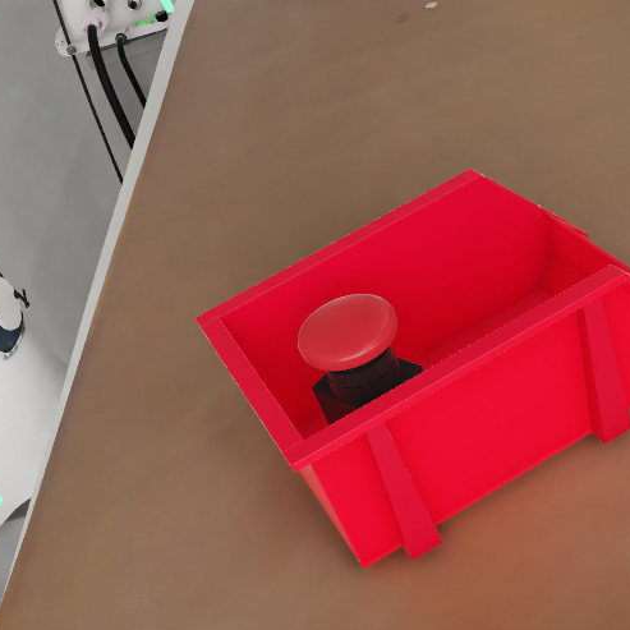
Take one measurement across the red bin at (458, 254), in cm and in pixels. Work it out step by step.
Physical span: about 12.5 cm
Opposite edges: (393, 210), (544, 461)
Span in the image = sqrt((544 - 393)^2 + (461 - 210)^2) = 293 px
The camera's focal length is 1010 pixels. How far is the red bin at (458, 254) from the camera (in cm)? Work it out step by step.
Depth = focal length * physical span / span in the image = 1010 * 12.5 / 293 = 43.1 cm
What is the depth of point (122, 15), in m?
1.28
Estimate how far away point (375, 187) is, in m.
0.61
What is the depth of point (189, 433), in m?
0.49
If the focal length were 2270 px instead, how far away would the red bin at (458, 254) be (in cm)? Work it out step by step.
Depth = focal length * physical span / span in the image = 2270 * 12.5 / 293 = 96.8 cm
